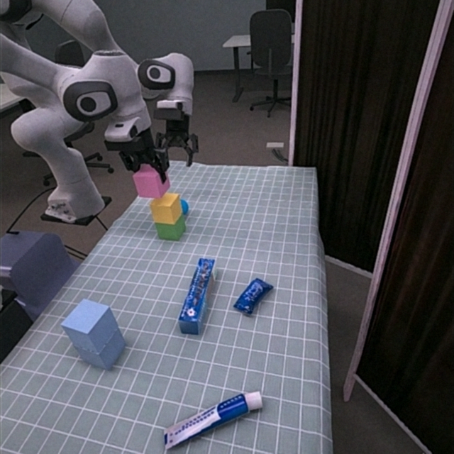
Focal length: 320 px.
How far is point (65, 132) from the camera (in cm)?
103.6
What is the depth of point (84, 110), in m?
0.697
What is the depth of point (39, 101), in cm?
100.7
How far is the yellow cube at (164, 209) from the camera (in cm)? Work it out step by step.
Actual size ≈ 9.6 cm
Opposite edges: (151, 212), (181, 206)
Size in pixels = √((181 − 151)² + (212 − 206)²) = 31 px
Depth = focal length × actual size ÷ size in pixels = 320 × 9.6 ÷ 31 = 99.1 cm
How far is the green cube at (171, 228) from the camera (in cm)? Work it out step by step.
Actual size ≈ 9.9 cm
Opposite edges: (157, 233), (185, 225)
Size in pixels = √((185 − 157)² + (233 − 225)²) = 29 px
Depth = focal length × actual size ÷ size in pixels = 320 × 9.9 ÷ 29 = 109.2 cm
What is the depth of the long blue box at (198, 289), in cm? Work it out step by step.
Actual size ≈ 21.2 cm
Opposite edges: (187, 334), (207, 258)
Size in pixels = √((207 − 187)² + (334 − 258)²) = 79 px
Depth = focal length × actual size ÷ size in pixels = 320 × 21.2 ÷ 79 = 85.9 cm
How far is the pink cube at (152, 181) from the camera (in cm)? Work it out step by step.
Actual size ≈ 10.1 cm
Opposite edges: (134, 181), (169, 181)
Size in pixels = 169 − 134 = 35 px
Depth = focal length × actual size ÷ size in pixels = 320 × 10.1 ÷ 35 = 92.3 cm
